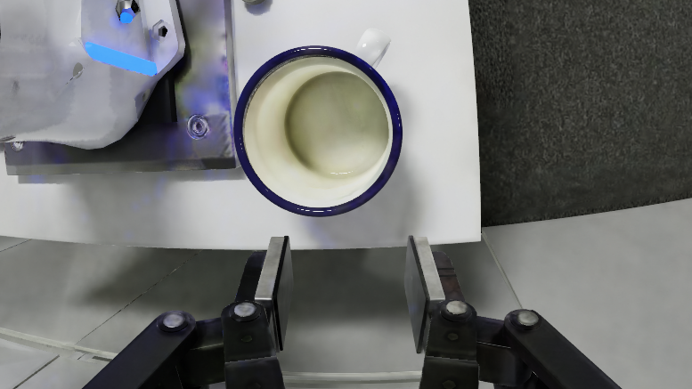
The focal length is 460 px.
Relative to the jaws, the side-to-side position of the spot at pixel <58, 232> is 27.4cm left.
The axial distance from the jaws to the white mug is 17.0cm.
Distance from the claw tips to the spot at pixel <83, 197> is estimated at 31.1cm.
In the pointing direction, the distance still to close between the jaws and the spot at pixel <58, 232> is 18.4cm.
Relative to the gripper, the white mug is on the left.
The spot at pixel <323, 211> lies ahead of the gripper tips, along the gripper axis, by 8.4cm.
Aligning the TCP with the spot at pixel <323, 211> requires a shift to the left.
